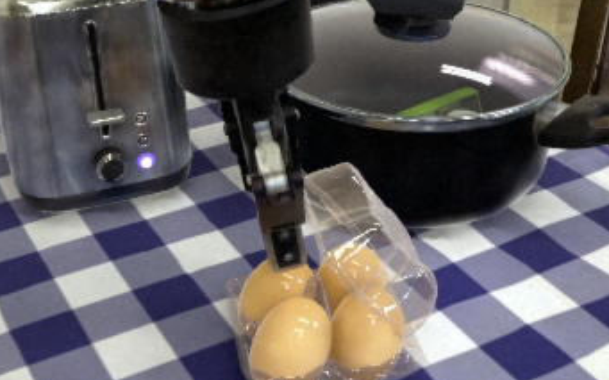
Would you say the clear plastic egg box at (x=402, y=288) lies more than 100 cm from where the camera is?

Nope

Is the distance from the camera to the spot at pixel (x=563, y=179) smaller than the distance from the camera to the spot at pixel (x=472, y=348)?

Nope

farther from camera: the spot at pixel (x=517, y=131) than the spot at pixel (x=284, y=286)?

Yep

